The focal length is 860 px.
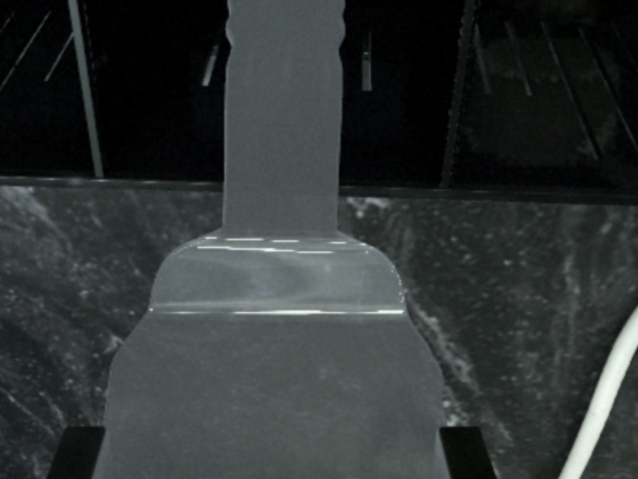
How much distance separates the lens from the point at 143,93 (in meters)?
0.206

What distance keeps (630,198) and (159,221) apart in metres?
0.197

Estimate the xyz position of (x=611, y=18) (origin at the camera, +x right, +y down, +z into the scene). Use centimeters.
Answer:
(7.5, -5.6, 22.2)

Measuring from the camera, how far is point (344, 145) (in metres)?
0.190

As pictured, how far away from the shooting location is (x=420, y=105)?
0.669 feet

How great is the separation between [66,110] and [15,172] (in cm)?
2.6

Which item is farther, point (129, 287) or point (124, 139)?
point (129, 287)

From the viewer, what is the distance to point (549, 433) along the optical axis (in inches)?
15.93

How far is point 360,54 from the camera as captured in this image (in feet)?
0.734

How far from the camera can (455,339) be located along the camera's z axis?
0.366 m

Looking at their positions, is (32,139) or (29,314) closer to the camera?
(32,139)

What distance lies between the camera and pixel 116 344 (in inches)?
14.75

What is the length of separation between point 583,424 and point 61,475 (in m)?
0.301

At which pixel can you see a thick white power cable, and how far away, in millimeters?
[614,368], 360 millimeters

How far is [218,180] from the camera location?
7.01 inches

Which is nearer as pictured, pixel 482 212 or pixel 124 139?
pixel 124 139

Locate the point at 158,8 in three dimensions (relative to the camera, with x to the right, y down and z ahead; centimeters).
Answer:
(-4.2, -6.0, 22.2)

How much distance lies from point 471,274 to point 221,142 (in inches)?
6.97
